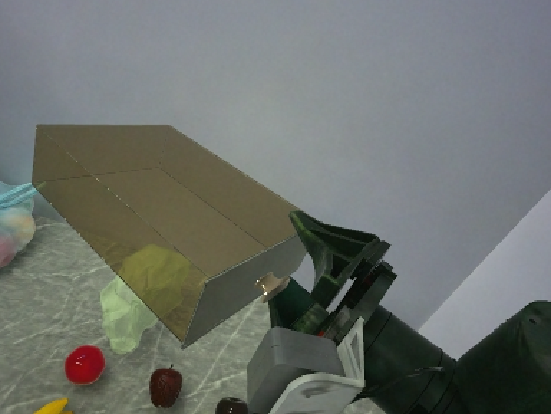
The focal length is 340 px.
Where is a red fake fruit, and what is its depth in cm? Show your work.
Location: (89, 358)
Opposite edges: (85, 345), (85, 384)
Size in the image = 384 - 345 = 39 px
Physical size: about 7.0 cm
Distance = focal length * physical size / size in the image = 340 * 7.0 / 39 = 61.0 cm
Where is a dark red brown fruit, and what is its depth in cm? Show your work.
Location: (159, 381)
Opposite edges: (149, 385), (181, 385)
Size in the image = 181 - 149 = 32 px
Physical size: about 6.1 cm
Distance = focal length * physical size / size in the image = 340 * 6.1 / 32 = 64.8 cm
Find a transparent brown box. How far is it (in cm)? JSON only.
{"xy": [192, 230], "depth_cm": 23.7}
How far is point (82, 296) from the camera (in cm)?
81.4
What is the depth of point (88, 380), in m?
0.639
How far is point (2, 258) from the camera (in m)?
0.790
